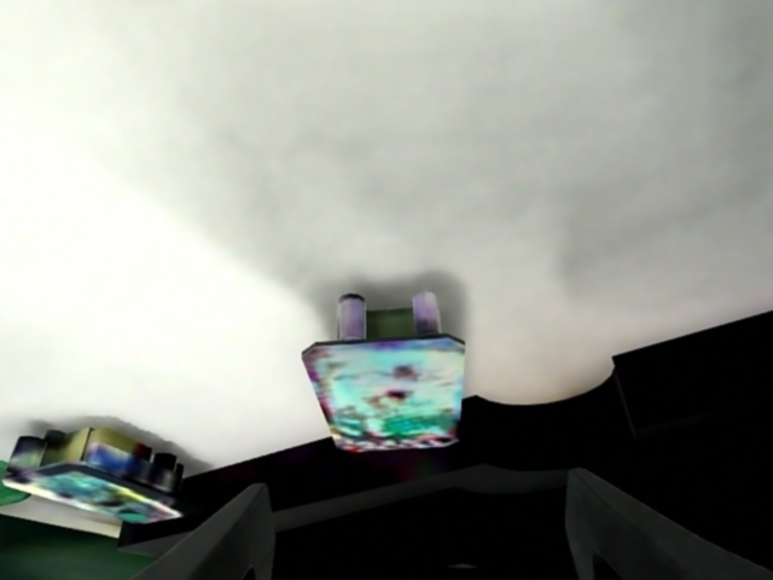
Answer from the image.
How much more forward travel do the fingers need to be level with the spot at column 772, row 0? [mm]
About 8 mm, forward only.

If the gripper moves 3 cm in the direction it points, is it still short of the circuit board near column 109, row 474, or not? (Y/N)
Y.

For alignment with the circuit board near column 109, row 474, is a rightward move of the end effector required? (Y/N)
N.

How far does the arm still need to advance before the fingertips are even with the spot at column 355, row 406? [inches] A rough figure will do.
Approximately 2 in.

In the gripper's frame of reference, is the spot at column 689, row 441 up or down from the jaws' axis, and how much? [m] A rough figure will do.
The gripper's vertical error to the spot at column 689, row 441, expressed in its own frame, is 0.02 m down.

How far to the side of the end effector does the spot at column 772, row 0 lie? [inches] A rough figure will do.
2 in right, more or less.

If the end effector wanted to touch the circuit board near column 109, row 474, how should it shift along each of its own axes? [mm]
Shift 100 mm left, 49 mm down and 69 mm forward.

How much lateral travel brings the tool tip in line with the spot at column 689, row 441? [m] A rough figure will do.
0.08 m right or so.

